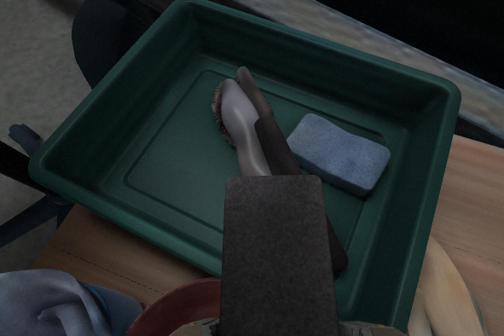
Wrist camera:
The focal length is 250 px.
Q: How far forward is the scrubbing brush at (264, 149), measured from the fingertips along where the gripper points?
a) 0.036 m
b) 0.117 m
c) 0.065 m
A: b) 0.117 m
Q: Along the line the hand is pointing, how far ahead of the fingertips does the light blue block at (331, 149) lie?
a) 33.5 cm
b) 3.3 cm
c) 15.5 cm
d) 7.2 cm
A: c) 15.5 cm
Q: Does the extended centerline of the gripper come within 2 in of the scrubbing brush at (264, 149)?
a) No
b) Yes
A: a) No
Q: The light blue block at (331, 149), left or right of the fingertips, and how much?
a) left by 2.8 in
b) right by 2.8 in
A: b) right by 2.8 in
